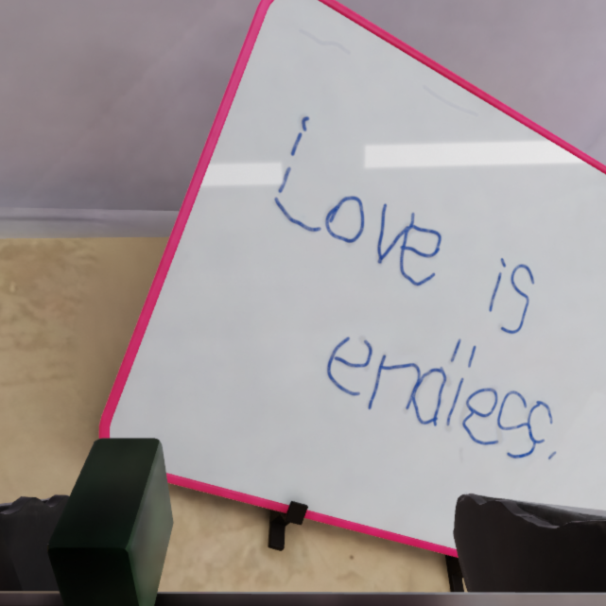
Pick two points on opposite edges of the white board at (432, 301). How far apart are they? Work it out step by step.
True span ≈ 30.0 cm
Edges: (346, 529), (507, 106)
Apparent span = √((507 − 346)² + (529 − 106)²) = 453 px
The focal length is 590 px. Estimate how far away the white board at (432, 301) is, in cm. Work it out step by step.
Depth = focal length × true span ÷ apparent span = 590 × 30.0 ÷ 453 = 39.1 cm
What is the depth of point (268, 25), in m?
0.338
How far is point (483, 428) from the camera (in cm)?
41.6
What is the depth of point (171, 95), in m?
0.454
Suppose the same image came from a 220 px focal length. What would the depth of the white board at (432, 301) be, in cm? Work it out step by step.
Depth = focal length × true span ÷ apparent span = 220 × 30.0 ÷ 453 = 14.6 cm
